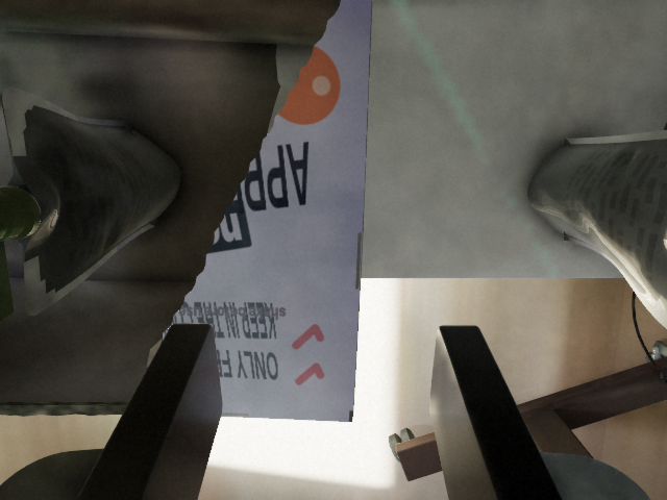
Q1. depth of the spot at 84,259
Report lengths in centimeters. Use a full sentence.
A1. Measured from the camera, the spot at 84,259 is 19.1 centimetres away.

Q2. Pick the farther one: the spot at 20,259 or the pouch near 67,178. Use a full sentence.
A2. Of the spot at 20,259 and the pouch near 67,178, the one farther from the camera is the spot at 20,259.

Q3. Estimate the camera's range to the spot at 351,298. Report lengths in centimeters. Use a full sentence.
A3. The camera is separated from the spot at 351,298 by 14.3 centimetres.

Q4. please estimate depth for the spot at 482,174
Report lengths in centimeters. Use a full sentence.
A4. Judging by eye, the spot at 482,174 is 26.7 centimetres from the camera.

